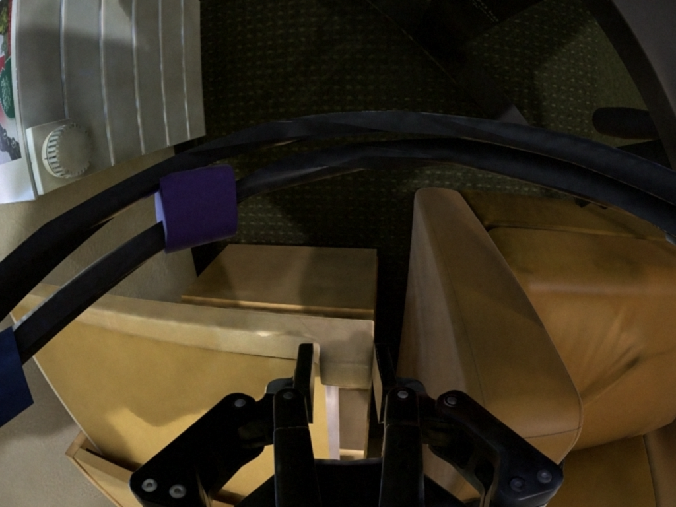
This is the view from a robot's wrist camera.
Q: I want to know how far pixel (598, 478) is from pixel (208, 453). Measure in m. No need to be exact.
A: 0.91m
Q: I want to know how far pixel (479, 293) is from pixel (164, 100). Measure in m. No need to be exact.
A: 0.57m
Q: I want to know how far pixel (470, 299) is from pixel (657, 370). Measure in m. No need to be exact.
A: 0.54m
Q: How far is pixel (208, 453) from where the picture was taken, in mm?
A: 94mm
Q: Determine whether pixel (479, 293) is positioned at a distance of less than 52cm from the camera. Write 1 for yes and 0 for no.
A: 1
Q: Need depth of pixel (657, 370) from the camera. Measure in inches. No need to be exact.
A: 17in
